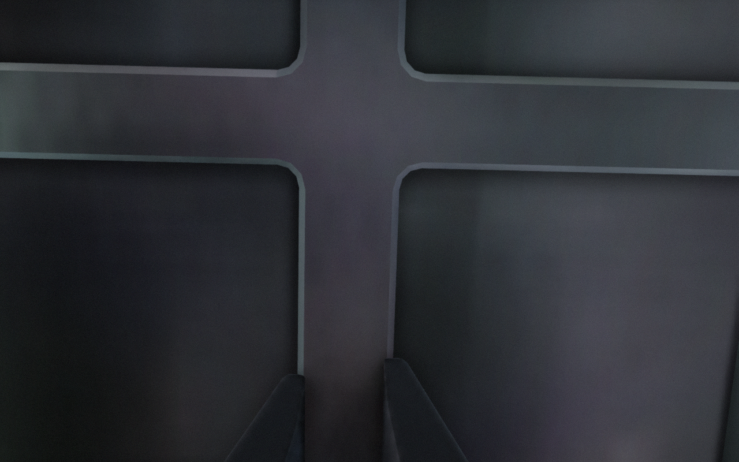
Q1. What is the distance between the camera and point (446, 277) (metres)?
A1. It's about 0.120 metres away.

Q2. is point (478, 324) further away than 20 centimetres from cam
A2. No

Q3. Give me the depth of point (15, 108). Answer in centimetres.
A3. Close to 10.0 centimetres.

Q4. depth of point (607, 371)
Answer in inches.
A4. 4.9 inches from the camera.

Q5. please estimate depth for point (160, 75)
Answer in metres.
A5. Close to 0.099 metres.

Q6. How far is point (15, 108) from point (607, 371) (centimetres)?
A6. Looks like 9.9 centimetres.

